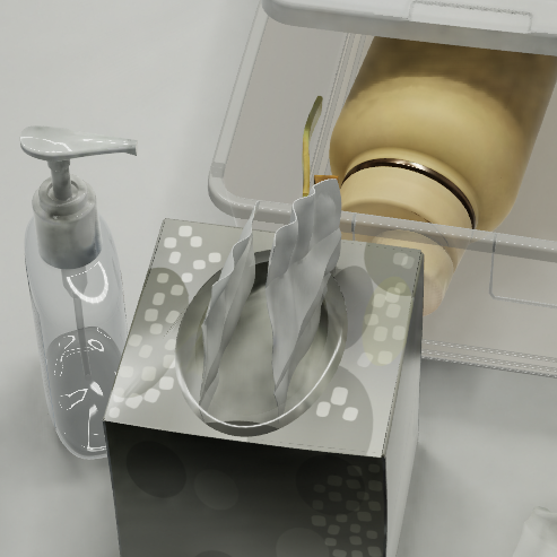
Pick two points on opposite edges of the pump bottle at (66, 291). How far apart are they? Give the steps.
Actual size ~ 4.1 cm
Endpoints: (29, 290), (124, 295)
Apparent size = sqrt((124 - 29)**2 + (295 - 290)**2) = 95 px
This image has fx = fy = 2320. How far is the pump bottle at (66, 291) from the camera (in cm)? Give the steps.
Depth = focal length * actual size / apparent size = 2320 * 4.1 / 95 = 100.1 cm
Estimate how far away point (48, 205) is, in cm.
97.0
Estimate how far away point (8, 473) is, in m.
1.05
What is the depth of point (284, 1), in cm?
107.9
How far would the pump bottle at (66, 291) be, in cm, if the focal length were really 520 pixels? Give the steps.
Depth = focal length * actual size / apparent size = 520 * 4.1 / 95 = 22.4 cm
